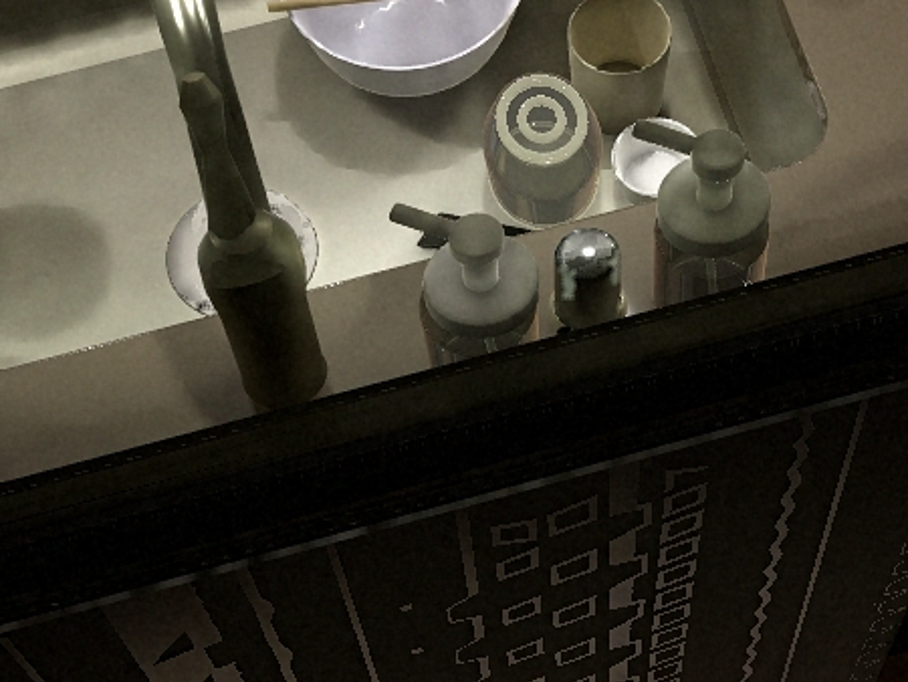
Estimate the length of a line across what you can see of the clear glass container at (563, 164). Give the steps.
True size ≈ 8.3 cm
Opposite edges: (485, 161), (601, 138)
Size in pixels = √((601 − 485)² + (161 − 138)²) = 118 px
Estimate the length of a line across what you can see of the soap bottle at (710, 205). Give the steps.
True size ≈ 6.2 cm
Opposite edges: (655, 213), (770, 198)
Size in pixels = √((770 − 655)² + (213 − 198)²) = 116 px
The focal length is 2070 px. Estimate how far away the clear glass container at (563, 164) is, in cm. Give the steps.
Depth = focal length × true size / size in pixels = 2070 × 8.3 / 118 = 145.6 cm
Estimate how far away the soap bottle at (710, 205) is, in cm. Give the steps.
Depth = focal length × true size / size in pixels = 2070 × 6.2 / 116 = 110.6 cm
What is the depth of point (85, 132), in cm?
153.8
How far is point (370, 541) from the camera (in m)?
1.219
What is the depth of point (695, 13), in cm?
154.0
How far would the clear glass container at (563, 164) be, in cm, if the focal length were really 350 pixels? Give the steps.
Depth = focal length × true size / size in pixels = 350 × 8.3 / 118 = 24.6 cm
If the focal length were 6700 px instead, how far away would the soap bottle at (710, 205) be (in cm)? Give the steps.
Depth = focal length × true size / size in pixels = 6700 × 6.2 / 116 = 358.1 cm
